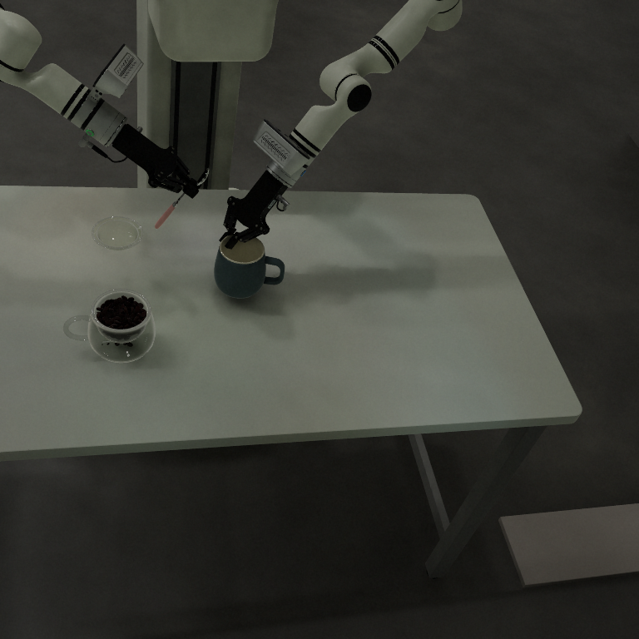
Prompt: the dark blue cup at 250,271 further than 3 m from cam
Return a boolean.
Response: false

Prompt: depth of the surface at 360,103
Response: Looks like 1.22 m.

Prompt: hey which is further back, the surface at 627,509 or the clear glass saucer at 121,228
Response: The surface at 627,509 sits farther back.

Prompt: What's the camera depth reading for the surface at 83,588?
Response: Its depth is about 1.69 m.

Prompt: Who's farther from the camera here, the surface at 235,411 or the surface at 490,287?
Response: The surface at 490,287 is the more distant one.

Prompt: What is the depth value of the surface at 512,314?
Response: 1.45 m.

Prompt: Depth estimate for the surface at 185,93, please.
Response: About 1.60 m from the camera.

